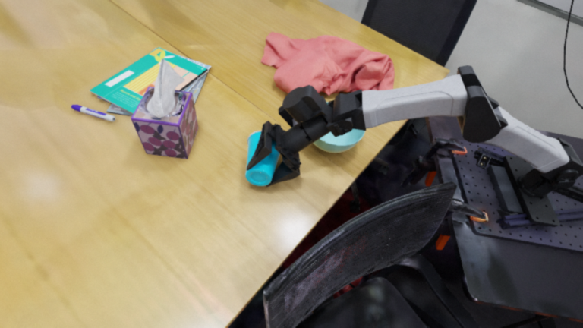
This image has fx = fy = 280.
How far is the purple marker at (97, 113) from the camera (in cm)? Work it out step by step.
Actual size: about 9.4 cm
Opposite edges: (80, 108), (115, 119)
Size in pixels = sqrt((115 - 80)^2 + (119 - 108)^2) = 37 px
Depth = focal length * actual size / size in pixels = 280 * 9.4 / 37 = 71.1 cm
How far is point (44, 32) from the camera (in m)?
0.962
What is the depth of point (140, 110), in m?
0.649
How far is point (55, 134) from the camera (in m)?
0.733
